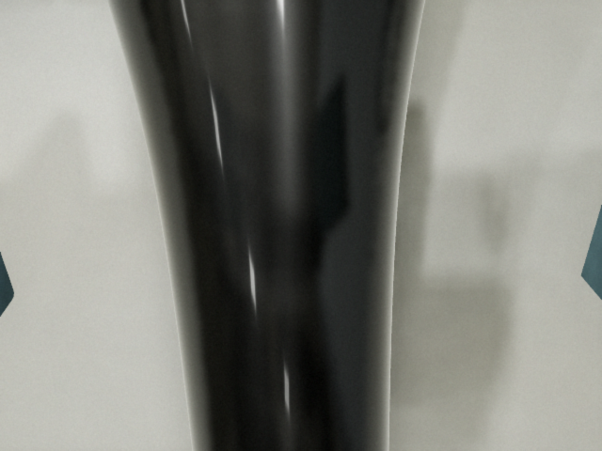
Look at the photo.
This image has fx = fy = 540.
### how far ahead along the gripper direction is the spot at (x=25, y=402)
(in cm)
around 4.1 centimeters

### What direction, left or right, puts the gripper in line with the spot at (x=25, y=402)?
left

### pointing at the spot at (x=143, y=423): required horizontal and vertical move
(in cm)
4.1 centimeters left / 8.6 centimeters down

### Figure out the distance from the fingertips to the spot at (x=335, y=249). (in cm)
around 2.6 centimeters

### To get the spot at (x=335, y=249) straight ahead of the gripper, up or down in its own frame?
down

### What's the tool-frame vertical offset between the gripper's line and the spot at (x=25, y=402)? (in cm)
8.1 centimeters down

